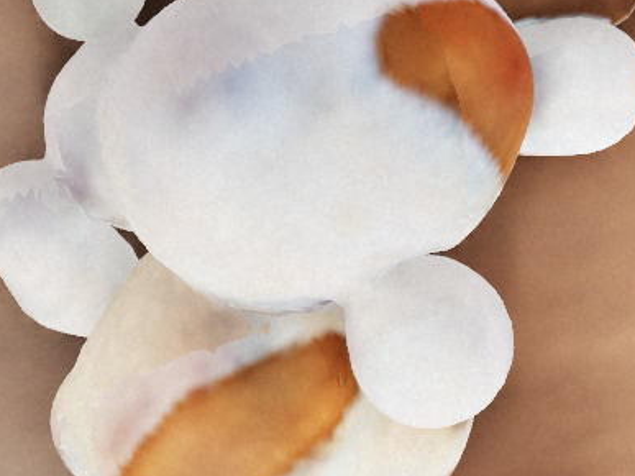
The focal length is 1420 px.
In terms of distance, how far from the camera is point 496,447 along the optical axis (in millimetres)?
142

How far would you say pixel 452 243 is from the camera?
109 millimetres

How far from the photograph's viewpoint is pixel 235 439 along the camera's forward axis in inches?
4.17

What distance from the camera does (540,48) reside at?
11.1 centimetres

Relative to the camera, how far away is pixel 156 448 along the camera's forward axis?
107 millimetres

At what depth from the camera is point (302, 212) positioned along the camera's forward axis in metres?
0.098

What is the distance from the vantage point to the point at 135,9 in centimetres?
11.2

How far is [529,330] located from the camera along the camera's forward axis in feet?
0.446
